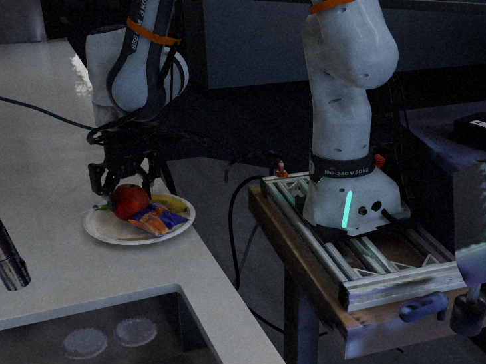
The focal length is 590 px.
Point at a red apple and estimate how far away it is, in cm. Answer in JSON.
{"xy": [126, 205], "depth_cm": 118.9}
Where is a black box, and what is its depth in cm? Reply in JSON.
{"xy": [472, 126], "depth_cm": 119.0}
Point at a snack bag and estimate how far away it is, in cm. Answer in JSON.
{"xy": [150, 218], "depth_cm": 118.0}
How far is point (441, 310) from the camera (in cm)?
100.2
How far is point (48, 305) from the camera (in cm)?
99.9
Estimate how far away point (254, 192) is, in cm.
141.8
